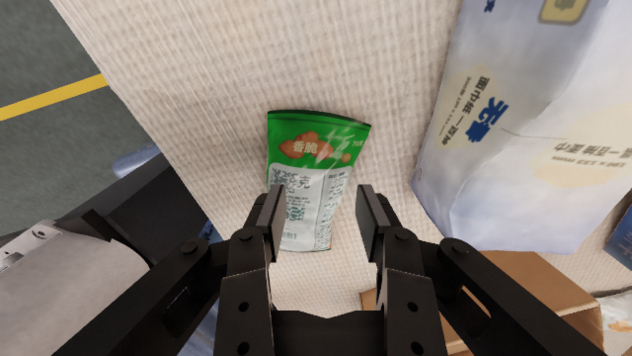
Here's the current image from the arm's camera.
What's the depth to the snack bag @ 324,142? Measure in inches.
8.2in
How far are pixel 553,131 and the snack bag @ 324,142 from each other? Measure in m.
0.157m
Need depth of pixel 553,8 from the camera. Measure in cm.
11.3cm
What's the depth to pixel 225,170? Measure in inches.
9.9in
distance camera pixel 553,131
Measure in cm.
12.6cm
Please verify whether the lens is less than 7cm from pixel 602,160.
no
